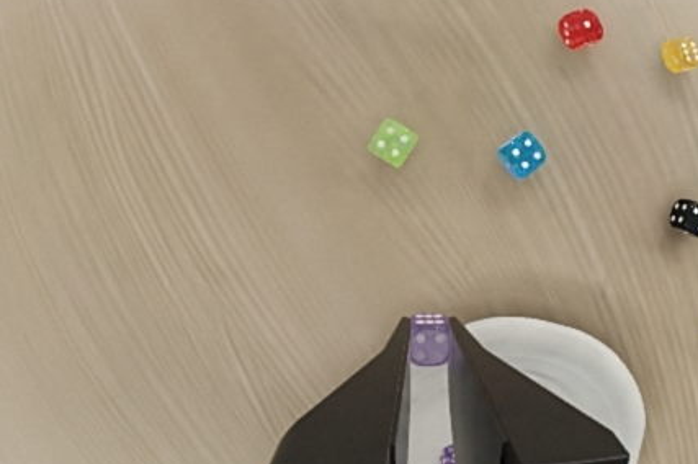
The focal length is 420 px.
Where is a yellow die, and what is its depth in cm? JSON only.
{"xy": [680, 51], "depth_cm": 13.7}
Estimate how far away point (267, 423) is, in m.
0.187
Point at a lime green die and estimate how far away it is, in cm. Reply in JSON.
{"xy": [398, 146], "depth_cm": 14.7}
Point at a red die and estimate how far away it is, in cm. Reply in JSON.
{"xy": [572, 23], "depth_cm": 13.6}
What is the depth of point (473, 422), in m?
0.093
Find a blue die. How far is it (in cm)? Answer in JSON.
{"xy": [527, 147], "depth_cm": 14.7}
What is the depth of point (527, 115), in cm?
15.8
